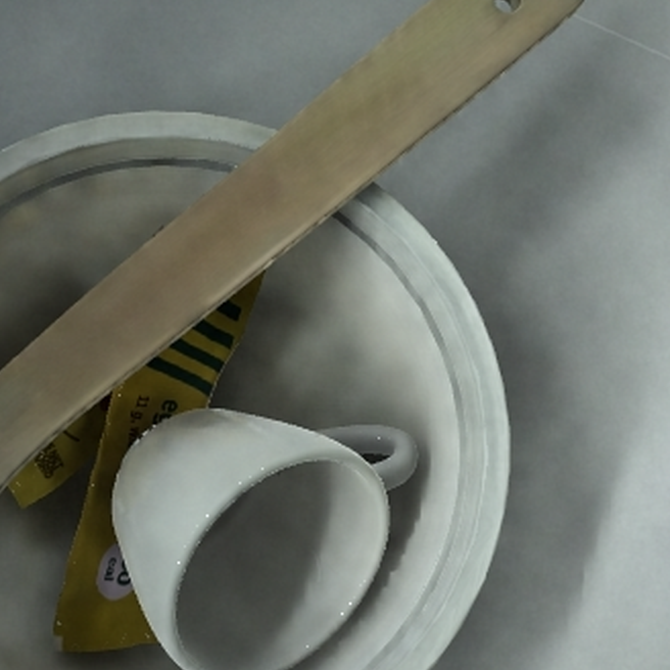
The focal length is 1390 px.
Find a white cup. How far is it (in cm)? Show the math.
Pixel: (229, 593)
Endpoints: (116, 536), (379, 563)
Span in the image = sqrt((379 - 116)^2 + (563 - 536)^2) = 264 px
Actual span: about 6.4 cm
Depth = focal length * actual span / span in the image = 1390 * 6.4 / 264 = 33.7 cm
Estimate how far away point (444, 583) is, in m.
0.326
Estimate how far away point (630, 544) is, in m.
0.384
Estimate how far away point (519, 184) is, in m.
0.393
